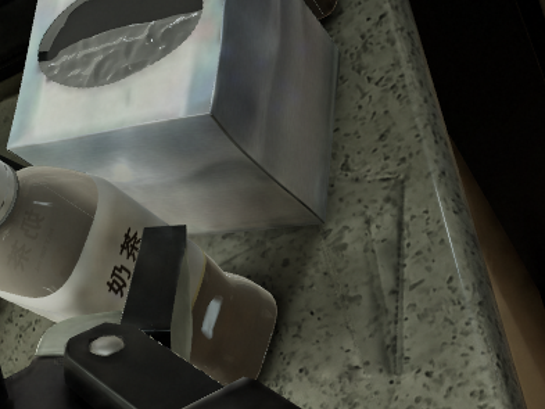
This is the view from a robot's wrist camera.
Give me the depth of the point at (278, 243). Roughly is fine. Around 50 cm
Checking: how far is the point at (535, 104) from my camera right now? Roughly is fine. Around 81 cm
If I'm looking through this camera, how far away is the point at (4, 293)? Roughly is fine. Around 36 cm
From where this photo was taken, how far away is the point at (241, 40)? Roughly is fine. Around 42 cm
